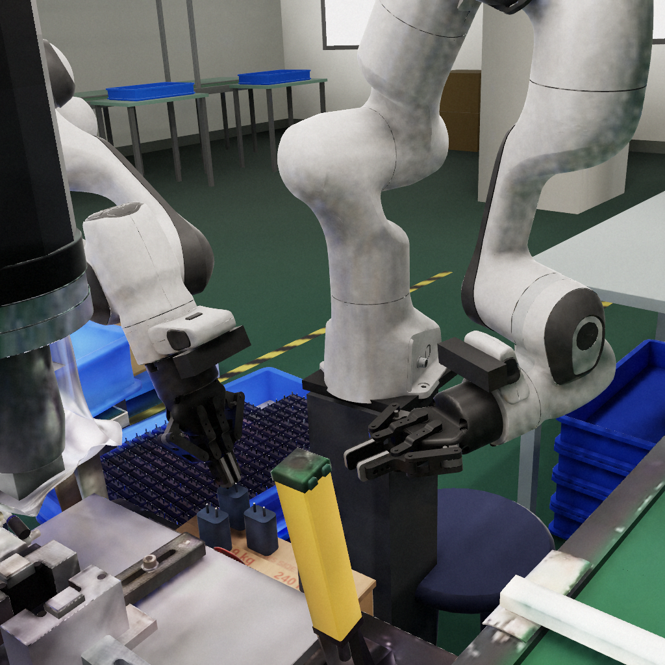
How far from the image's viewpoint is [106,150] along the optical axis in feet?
3.283

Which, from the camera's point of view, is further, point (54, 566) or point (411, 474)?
point (411, 474)

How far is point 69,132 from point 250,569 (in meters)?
0.598

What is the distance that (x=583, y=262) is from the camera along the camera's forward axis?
1678 millimetres

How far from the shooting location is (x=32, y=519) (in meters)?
2.214

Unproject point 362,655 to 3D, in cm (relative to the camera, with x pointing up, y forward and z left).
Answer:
(-29.6, 70.1, -2.7)

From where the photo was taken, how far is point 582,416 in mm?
2024

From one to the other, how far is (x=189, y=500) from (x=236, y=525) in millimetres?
478

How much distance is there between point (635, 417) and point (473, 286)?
4.385ft

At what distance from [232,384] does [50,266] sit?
1275 millimetres

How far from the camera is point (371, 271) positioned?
99.8 cm

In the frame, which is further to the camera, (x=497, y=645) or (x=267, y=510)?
(x=267, y=510)

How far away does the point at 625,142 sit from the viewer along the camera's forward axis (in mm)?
743

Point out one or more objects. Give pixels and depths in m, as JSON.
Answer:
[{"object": "dark metal bar", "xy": [141, 575], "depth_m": 0.734}, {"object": "yellow light curtain", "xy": [326, 570], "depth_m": 0.582}]

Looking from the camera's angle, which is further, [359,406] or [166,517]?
[166,517]

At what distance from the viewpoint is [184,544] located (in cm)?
76.6

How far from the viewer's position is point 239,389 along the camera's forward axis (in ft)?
5.808

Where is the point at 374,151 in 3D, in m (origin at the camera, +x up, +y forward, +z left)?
(0.220, 0.930, -0.051)
